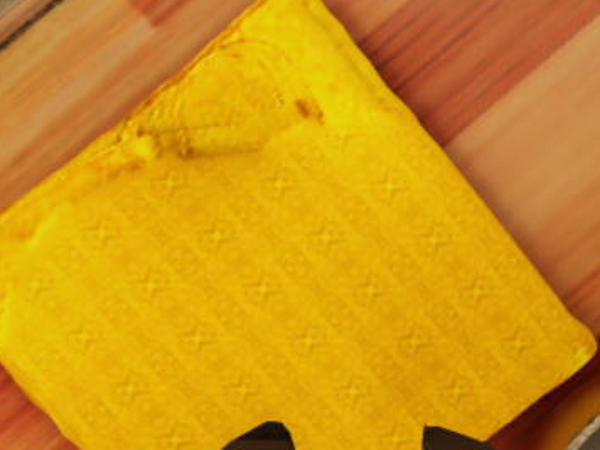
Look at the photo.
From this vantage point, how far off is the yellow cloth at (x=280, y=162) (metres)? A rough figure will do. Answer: 0.21 metres
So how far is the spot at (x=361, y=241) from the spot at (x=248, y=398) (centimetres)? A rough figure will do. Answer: 4 centimetres
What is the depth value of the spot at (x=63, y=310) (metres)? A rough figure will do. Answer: 0.20 metres
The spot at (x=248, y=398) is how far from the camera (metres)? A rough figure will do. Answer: 0.21 metres
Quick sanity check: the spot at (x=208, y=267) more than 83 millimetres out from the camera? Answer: yep
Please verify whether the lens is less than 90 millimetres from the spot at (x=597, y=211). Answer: nope
